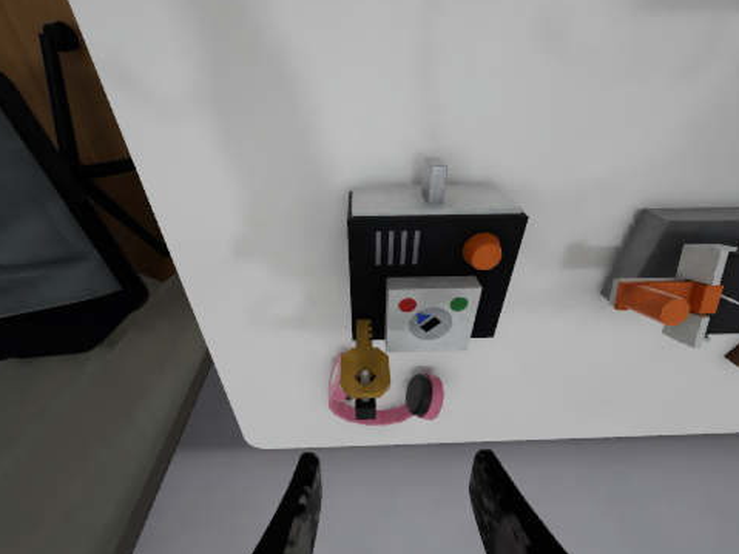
### Give the depth of the headphones at (421,385) relative to the camera. Report lengths in cm. Roughly is fine. Write numbers in words.
Thirty-two centimetres.

### How far is the phone stand at (661,246) from where the picture was taken (cm)? Roughly is fine. Write numbers in words.
Twenty-four centimetres.

### Estimate depth: the key at (381,378). Report lengths in cm. Roughly is fine. Write numbers in words.
Seventeen centimetres.

